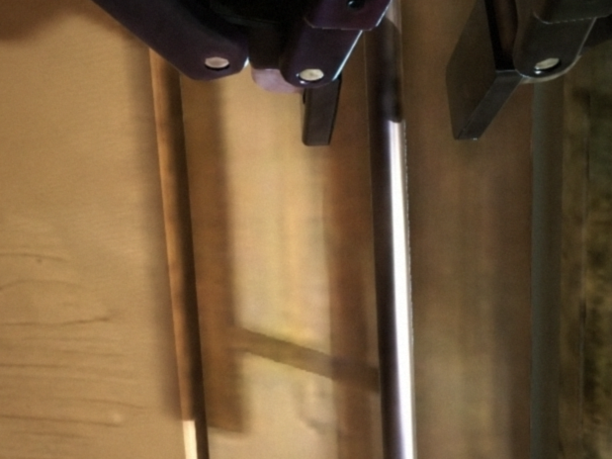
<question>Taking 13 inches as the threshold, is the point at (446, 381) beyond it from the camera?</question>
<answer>no</answer>
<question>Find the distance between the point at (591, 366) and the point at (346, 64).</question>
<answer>Approximately 4.6 inches.</answer>
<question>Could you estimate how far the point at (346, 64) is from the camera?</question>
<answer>I'd estimate 8.0 inches.</answer>
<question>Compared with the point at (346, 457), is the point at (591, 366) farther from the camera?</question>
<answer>no</answer>
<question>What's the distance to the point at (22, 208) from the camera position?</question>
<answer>Roughly 9.1 inches.</answer>
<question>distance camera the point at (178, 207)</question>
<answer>Estimated at 8.9 inches.</answer>
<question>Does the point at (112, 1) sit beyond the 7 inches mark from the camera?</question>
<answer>no</answer>
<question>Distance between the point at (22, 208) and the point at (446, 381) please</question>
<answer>About 6.6 inches.</answer>
